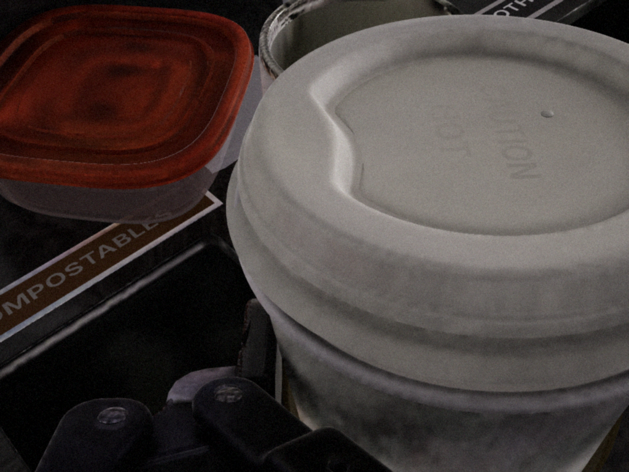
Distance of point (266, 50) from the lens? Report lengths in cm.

29.6 cm.

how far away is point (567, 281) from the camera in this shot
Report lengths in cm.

9.3 cm.

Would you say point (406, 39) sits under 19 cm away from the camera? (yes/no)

Yes.

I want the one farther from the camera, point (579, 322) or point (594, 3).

Point (594, 3).

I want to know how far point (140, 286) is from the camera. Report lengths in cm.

38.8 cm.

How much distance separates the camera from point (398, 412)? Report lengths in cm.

11.4 cm.

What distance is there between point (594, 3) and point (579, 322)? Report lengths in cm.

55.2 cm.

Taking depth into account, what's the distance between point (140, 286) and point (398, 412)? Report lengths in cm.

29.5 cm.

